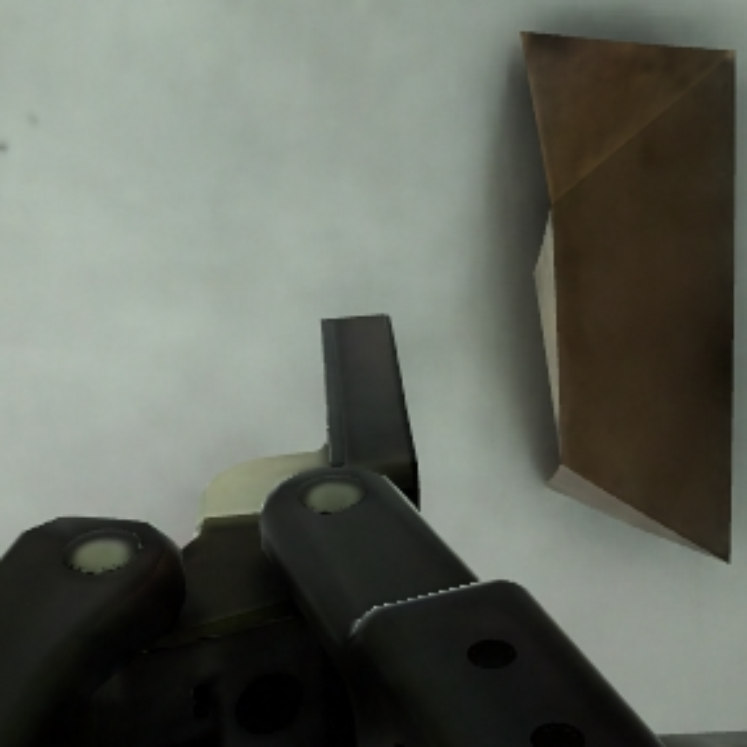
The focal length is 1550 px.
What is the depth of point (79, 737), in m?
0.119
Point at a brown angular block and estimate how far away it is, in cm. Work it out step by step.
Position in the image: (664, 458)
Endpoints: (628, 42), (628, 524)
Apparent span = 524 - 42 = 482 px
Actual span ≈ 6.0 cm
Distance = focal length * actual span / apparent span = 1550 * 6.0 / 482 = 19.3 cm
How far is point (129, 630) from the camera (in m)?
0.111
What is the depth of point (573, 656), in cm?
9.4
